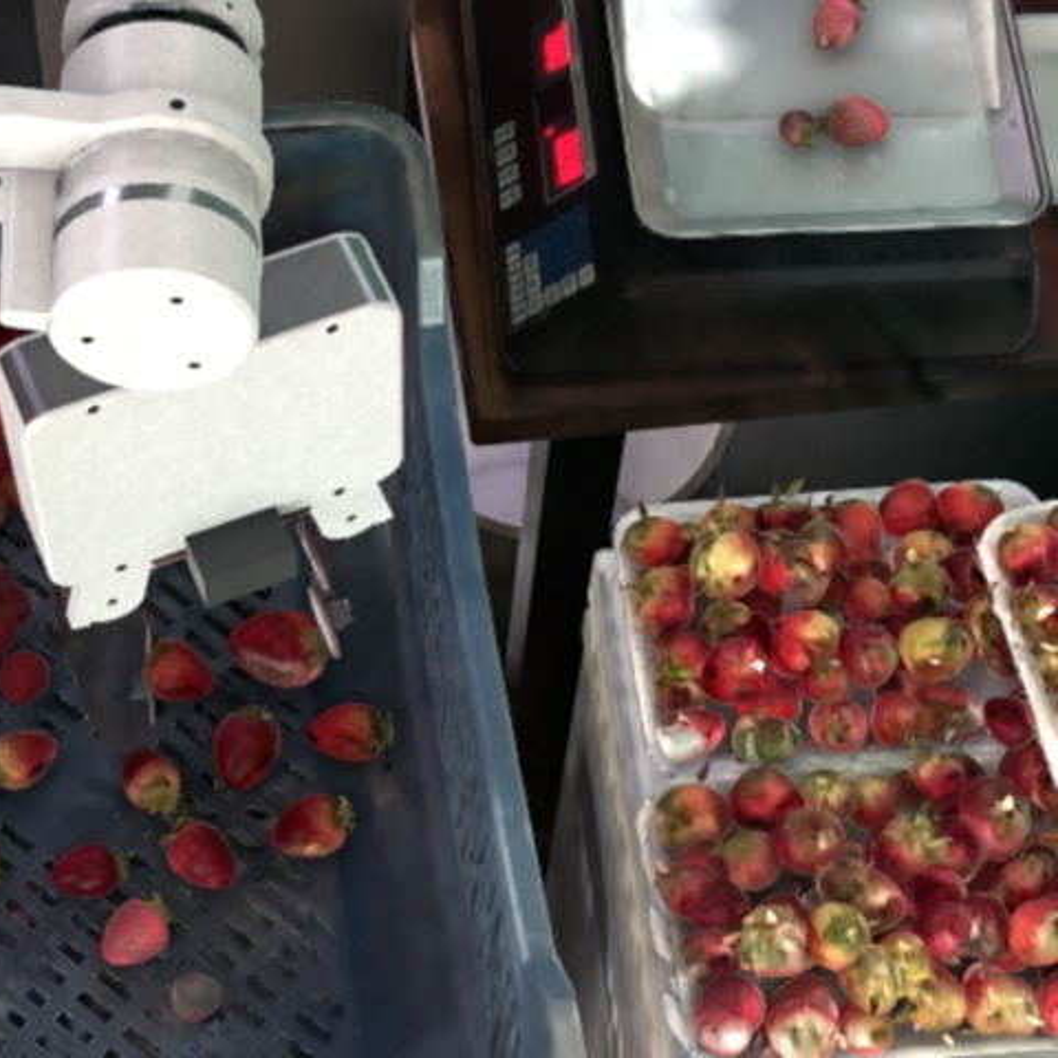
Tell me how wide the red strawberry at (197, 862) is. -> Approximately 4 centimetres.
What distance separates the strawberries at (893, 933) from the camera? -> It's roughly 132 centimetres from the lens.
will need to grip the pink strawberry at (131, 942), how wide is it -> Close to 4 centimetres.
